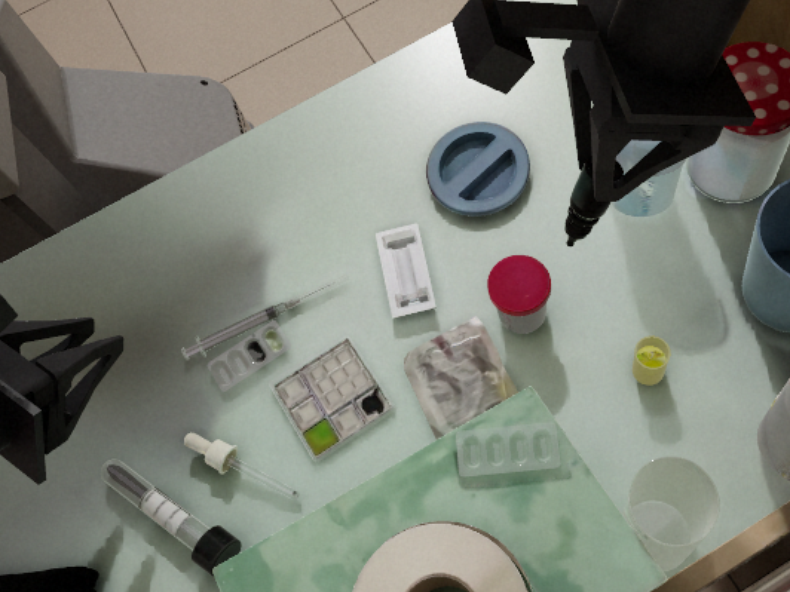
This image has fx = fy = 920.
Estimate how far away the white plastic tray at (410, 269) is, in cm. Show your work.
True span ≈ 3.8 cm
Opposite edges: (383, 275), (427, 266)
Span in pixels = √((427 − 383)² + (275 − 266)²) = 45 px
Depth = focal length × true span / span in pixels = 920 × 3.8 / 45 = 77.7 cm
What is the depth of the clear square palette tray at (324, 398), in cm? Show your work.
True span ≈ 7.6 cm
Opposite edges: (291, 423), (372, 370)
Span in pixels = √((372 − 291)² + (423 − 370)²) = 97 px
Depth = focal length × true span / span in pixels = 920 × 7.6 / 97 = 72.1 cm
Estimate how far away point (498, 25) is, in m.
0.432
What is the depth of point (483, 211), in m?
0.779
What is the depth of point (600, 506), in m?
0.557
